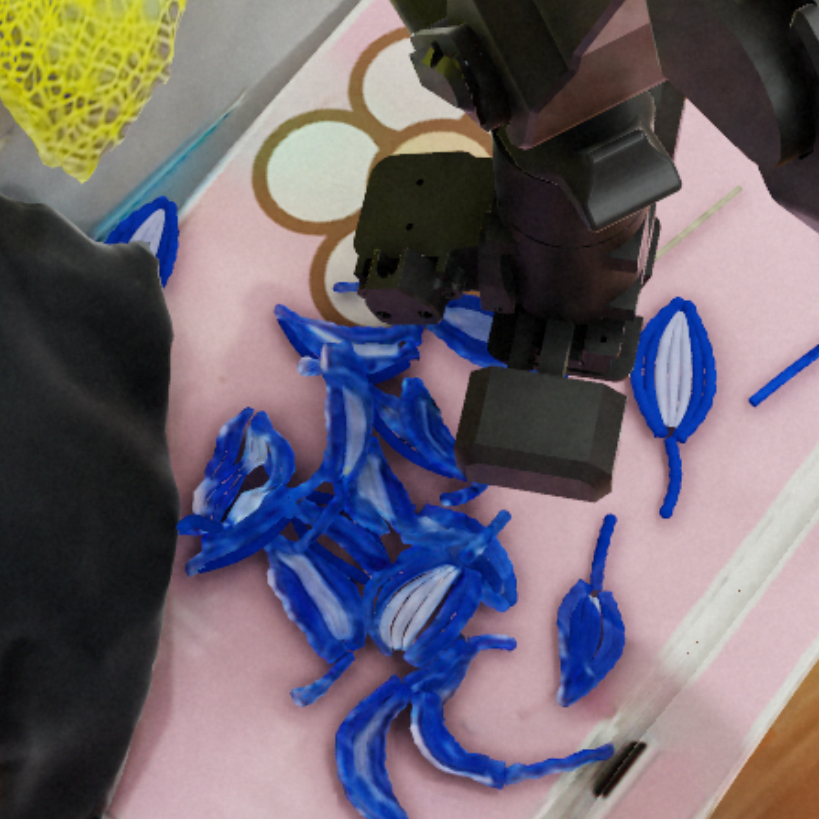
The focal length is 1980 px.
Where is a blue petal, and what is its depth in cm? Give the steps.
Location: (339, 607)
Endpoints: (291, 621), (362, 606)
Size in pixels = √((362 - 291)² + (621 - 606)²) = 73 px
Actual size ≈ 3.3 cm
Distance from the camera = focal length × actual size / size in pixels = 1980 × 3.3 / 73 = 89.5 cm
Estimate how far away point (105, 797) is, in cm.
86.9
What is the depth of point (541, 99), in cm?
60.1
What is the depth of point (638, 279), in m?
0.767
